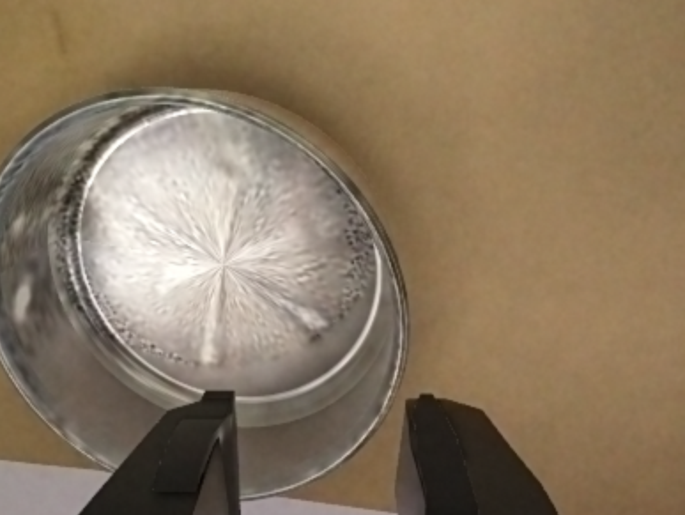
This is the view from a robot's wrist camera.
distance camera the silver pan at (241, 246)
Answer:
18.4 centimetres
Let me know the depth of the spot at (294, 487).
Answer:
17.2 centimetres
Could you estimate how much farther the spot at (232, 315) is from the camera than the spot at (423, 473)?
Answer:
9.0 centimetres
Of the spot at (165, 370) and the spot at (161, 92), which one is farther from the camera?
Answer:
the spot at (165, 370)
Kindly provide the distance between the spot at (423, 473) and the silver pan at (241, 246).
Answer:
9.5 centimetres
